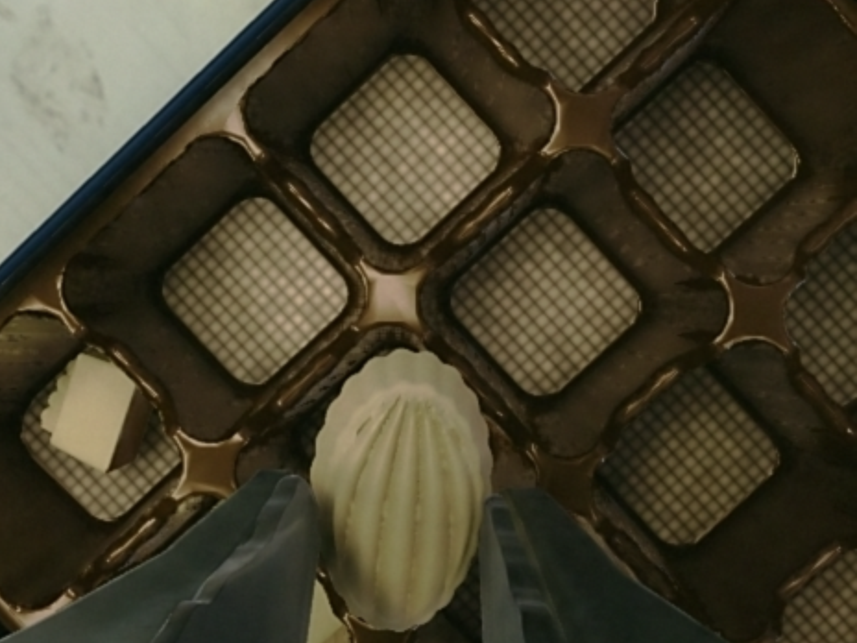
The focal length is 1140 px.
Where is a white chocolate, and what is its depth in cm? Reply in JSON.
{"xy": [386, 475], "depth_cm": 14.3}
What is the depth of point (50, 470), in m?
0.25
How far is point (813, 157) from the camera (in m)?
0.23
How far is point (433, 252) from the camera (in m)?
0.20
